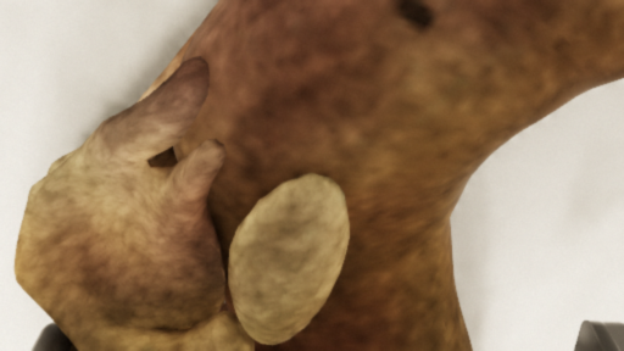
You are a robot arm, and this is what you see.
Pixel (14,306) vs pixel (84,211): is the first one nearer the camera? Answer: no
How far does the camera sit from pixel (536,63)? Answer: 75 millimeters
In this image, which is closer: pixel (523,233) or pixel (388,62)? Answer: pixel (388,62)
